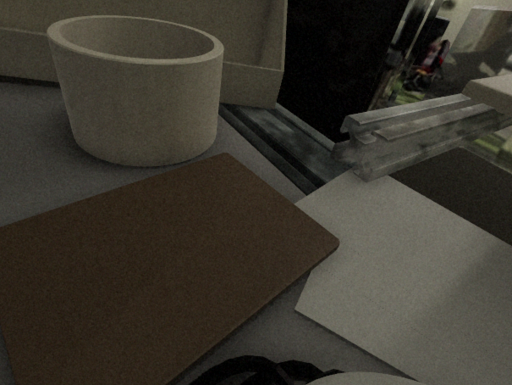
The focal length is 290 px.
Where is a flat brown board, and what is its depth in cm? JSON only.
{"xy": [170, 285], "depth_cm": 9.5}
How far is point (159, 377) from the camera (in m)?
0.074
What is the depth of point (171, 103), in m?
0.131
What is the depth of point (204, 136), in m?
0.158
